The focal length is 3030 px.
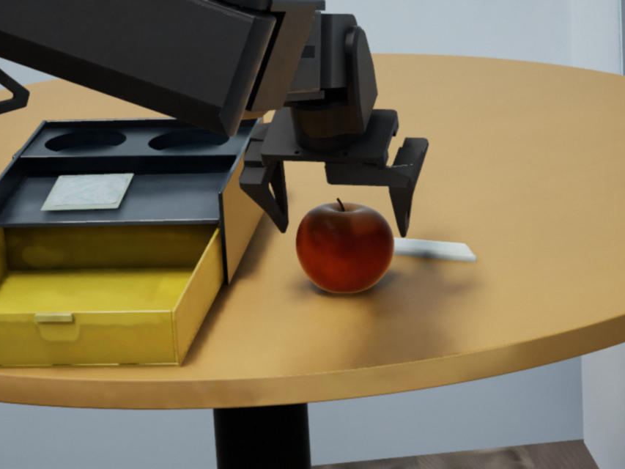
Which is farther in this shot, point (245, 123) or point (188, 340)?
point (245, 123)

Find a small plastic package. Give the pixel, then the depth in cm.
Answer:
[98, 187], 259.8 cm

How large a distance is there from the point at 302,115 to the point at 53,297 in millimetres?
284

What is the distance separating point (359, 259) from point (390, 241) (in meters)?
0.04

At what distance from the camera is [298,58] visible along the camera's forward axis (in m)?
2.19

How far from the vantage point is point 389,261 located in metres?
2.49

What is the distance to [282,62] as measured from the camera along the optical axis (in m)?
2.15

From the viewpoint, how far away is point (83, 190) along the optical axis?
8.497 feet

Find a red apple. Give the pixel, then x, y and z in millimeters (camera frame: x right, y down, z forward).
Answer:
(333,243), at (17, 7, 2467)

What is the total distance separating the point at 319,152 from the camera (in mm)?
2416

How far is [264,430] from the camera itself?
9.294ft

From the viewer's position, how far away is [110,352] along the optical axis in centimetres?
235.4

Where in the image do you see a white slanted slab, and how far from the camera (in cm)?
(449,254), 257.0 cm

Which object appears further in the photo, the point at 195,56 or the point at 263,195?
the point at 263,195

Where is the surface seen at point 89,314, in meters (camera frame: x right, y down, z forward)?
(-0.173, 0.062, 2.346)

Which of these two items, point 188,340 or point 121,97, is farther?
point 188,340

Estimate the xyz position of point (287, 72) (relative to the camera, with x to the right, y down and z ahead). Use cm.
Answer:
(-1.8, -11.6, 217.6)

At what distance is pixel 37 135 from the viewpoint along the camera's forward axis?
2727 mm

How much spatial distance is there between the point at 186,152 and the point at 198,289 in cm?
25.7

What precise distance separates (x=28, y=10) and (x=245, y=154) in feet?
1.52
